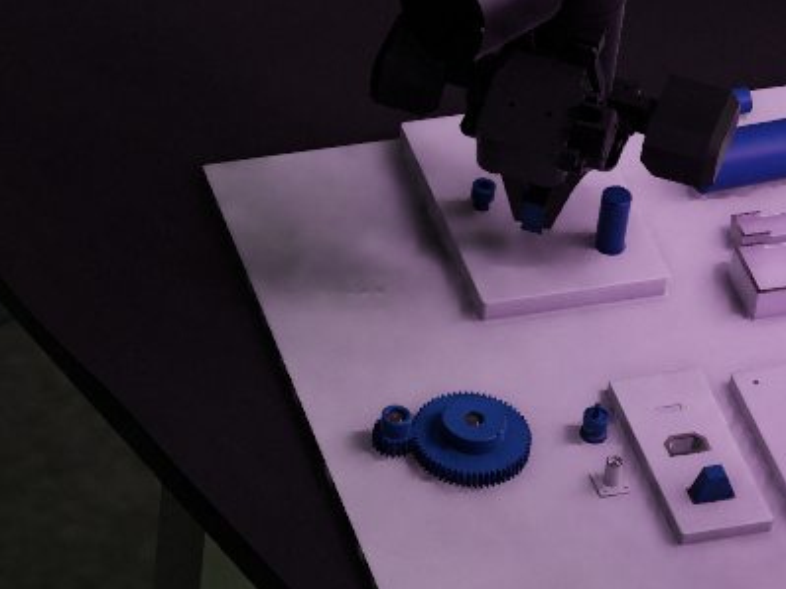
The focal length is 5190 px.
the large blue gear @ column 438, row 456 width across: 0.06m
